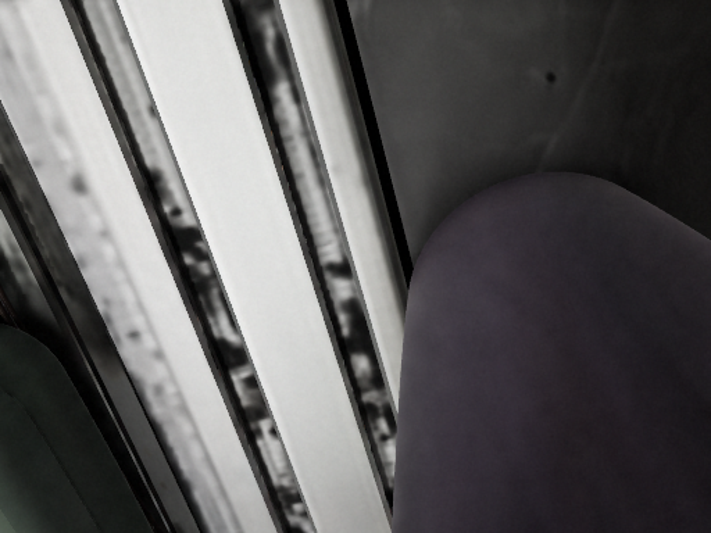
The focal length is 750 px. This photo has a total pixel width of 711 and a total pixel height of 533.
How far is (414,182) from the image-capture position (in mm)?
162

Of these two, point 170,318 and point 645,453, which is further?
point 170,318

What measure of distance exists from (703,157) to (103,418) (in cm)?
15.2

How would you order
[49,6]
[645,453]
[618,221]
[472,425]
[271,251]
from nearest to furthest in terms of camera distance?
[645,453] → [472,425] → [618,221] → [49,6] → [271,251]

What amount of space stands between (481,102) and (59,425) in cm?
11.2

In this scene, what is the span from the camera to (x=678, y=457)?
0.218ft

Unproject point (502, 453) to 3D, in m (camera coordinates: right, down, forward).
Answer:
(0.016, 0.020, 0.081)

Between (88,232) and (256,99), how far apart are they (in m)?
0.048

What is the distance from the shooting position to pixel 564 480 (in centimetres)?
7.1

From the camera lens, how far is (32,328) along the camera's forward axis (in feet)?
0.576

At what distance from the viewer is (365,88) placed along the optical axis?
16.4 cm

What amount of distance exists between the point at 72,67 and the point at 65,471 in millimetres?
84

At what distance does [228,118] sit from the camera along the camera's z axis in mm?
155

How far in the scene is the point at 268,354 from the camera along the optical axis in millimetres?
180

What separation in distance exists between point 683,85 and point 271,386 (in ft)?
0.374

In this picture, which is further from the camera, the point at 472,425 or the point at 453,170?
the point at 453,170

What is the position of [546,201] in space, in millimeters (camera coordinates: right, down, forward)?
(35, -12, 138)

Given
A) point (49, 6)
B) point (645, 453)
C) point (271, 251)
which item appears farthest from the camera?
point (271, 251)

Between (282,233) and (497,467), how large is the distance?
0.096 m

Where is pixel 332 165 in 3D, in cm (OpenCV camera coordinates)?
(-0.5, -2.1, 15.9)

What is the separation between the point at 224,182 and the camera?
6.32 inches

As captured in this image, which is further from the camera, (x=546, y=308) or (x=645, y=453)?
(x=546, y=308)

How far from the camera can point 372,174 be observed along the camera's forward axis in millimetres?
161
